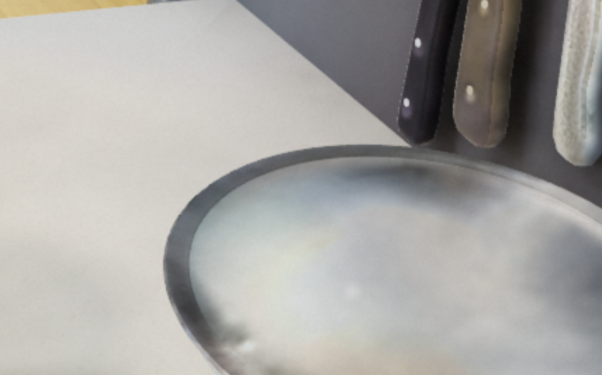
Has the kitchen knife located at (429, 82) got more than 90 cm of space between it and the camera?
Nope
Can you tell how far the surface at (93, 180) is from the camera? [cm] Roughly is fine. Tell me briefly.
Roughly 55 cm.
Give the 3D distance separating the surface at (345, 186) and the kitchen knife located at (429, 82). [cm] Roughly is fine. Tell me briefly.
Straight line: 17 cm.
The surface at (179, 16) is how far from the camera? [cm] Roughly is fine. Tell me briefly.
Roughly 76 cm.
